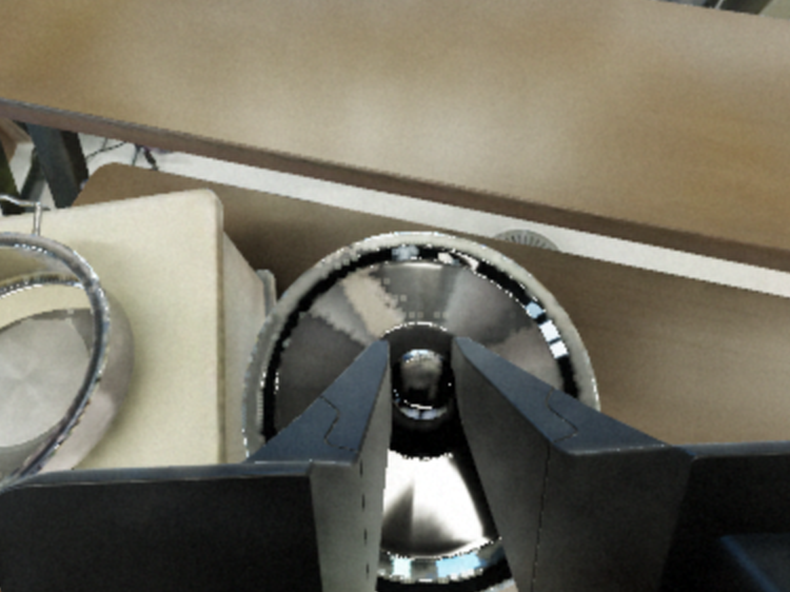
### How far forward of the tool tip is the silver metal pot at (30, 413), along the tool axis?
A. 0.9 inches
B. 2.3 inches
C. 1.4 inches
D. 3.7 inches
C. 1.4 inches

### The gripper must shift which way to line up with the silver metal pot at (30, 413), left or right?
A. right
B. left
B. left

